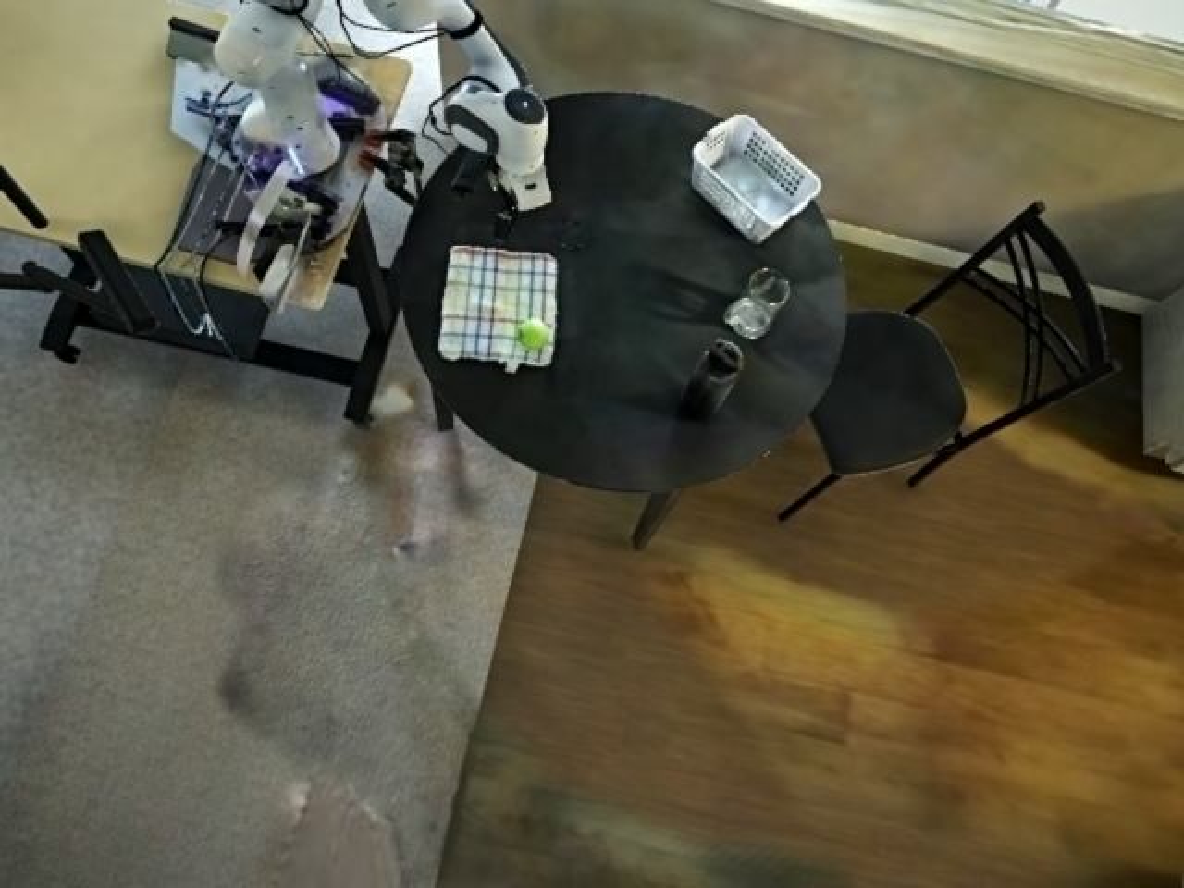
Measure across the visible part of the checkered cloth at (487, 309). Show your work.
Actual size ≈ 25.7 cm
Opposite edges: (442, 305), (554, 315)
Size in pixels = sqrt((554 - 442)^2 + (315 - 305)^2) = 112 px
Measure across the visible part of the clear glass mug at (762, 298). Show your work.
Actual size ≈ 17.0 cm
Opposite edges: (738, 332), (781, 274)
Size in pixels = sqrt((781 - 738)^2 + (332 - 274)^2) = 72 px
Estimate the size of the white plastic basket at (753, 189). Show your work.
Actual size ≈ 28.5 cm
Opposite edges: (706, 136), (791, 216)
Size in pixels = sqrt((791 - 706)^2 + (216 - 136)^2) = 117 px
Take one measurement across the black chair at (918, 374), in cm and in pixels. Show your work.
Actual size ≈ 44.8 cm
Opposite edges: (881, 308), (961, 450)
Size in pixels = sqrt((961 - 881)^2 + (450 - 308)^2) = 163 px
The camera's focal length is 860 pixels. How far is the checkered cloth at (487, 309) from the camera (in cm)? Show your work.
Depth = focal length * actual size / size in pixels = 860 * 25.7 / 112 = 197.3 cm
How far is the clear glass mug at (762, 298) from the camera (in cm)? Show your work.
Depth = focal length * actual size / size in pixels = 860 * 17.0 / 72 = 203.1 cm
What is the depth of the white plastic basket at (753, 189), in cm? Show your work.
Depth = focal length * actual size / size in pixels = 860 * 28.5 / 117 = 209.5 cm
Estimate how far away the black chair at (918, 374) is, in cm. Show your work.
Depth = focal length * actual size / size in pixels = 860 * 44.8 / 163 = 236.4 cm
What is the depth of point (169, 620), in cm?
238.9
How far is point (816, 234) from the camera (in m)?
2.13
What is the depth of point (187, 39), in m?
1.97
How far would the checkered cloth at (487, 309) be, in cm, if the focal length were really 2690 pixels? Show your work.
Depth = focal length * actual size / size in pixels = 2690 * 25.7 / 112 = 617.3 cm
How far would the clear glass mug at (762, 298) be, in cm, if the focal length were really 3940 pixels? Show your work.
Depth = focal length * actual size / size in pixels = 3940 * 17.0 / 72 = 930.3 cm
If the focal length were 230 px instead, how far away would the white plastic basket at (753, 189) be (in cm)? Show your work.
Depth = focal length * actual size / size in pixels = 230 * 28.5 / 117 = 56.0 cm
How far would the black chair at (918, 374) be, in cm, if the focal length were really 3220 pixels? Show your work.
Depth = focal length * actual size / size in pixels = 3220 * 44.8 / 163 = 885.0 cm
